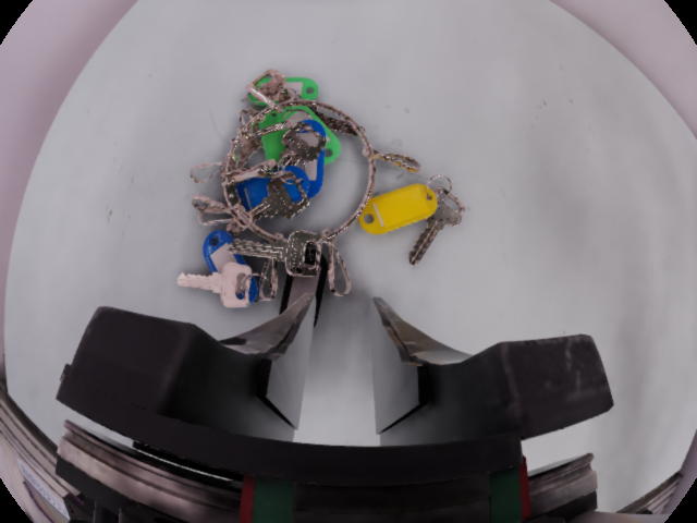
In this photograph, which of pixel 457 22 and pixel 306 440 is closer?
pixel 306 440

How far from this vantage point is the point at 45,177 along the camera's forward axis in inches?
5.94

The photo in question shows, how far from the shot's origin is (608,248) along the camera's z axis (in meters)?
0.169

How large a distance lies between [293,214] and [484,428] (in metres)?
0.140

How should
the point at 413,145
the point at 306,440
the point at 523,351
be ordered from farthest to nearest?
1. the point at 413,145
2. the point at 306,440
3. the point at 523,351

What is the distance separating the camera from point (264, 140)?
0.511ft

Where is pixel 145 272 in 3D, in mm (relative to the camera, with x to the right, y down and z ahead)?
(-131, 7, 150)

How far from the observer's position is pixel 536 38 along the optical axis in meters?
0.191

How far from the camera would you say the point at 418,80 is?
173 mm

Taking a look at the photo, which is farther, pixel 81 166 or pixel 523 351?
pixel 81 166

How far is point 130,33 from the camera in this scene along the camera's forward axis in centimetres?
17.0

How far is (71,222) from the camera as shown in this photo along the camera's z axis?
5.88 inches

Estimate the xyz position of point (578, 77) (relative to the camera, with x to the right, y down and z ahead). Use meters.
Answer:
(0.254, -0.202, 0.190)

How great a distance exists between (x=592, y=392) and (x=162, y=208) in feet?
0.682

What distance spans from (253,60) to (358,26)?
91 millimetres

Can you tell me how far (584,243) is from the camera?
16.8 cm

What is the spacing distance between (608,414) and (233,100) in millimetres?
411
